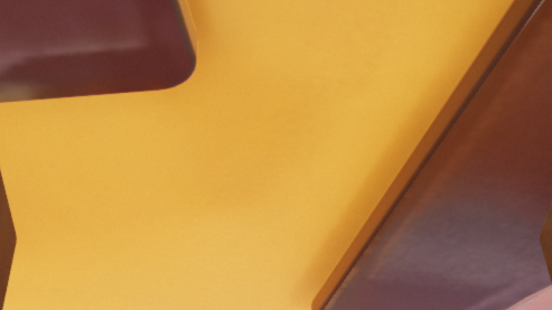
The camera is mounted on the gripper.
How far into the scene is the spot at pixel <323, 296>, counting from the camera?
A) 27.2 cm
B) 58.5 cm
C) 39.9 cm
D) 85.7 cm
A) 27.2 cm

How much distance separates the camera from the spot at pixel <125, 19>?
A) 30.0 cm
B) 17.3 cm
B) 17.3 cm

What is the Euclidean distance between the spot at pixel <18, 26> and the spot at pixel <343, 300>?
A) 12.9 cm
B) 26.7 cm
A) 12.9 cm

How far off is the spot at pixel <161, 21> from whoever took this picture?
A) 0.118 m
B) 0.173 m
B) 0.173 m

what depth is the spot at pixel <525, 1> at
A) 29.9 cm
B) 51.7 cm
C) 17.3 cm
C) 17.3 cm

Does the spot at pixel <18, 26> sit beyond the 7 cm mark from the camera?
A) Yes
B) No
A) Yes

